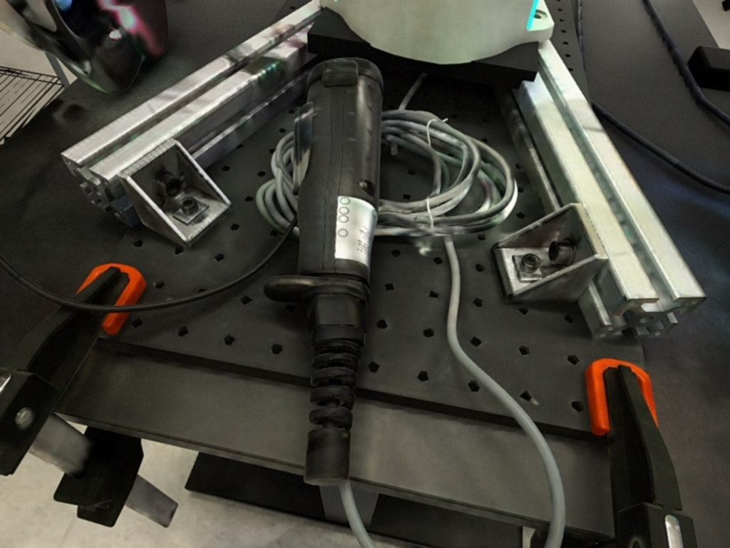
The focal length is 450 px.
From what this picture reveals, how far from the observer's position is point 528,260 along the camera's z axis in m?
0.258

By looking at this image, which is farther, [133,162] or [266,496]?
[266,496]

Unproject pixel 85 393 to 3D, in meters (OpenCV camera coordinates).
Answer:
(-0.140, 0.060, 0.225)

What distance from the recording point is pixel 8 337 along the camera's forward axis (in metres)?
0.241

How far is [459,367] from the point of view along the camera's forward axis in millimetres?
229

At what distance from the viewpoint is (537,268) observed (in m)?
0.253

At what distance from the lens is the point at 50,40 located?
311mm

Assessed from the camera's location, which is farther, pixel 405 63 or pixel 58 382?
pixel 405 63

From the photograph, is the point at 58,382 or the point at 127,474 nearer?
the point at 58,382

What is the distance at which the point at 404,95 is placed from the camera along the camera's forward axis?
1.230ft

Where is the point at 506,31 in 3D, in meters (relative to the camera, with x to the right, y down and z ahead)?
(0.102, -0.174, 0.322)

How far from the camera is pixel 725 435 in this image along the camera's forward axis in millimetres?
226

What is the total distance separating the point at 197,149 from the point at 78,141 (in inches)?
4.36

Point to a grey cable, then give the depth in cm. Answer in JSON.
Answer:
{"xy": [445, 139], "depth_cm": 29.7}

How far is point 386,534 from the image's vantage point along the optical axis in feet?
2.549

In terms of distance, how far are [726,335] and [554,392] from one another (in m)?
0.124

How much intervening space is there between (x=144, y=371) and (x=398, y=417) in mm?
134

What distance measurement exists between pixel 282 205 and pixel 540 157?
183 mm
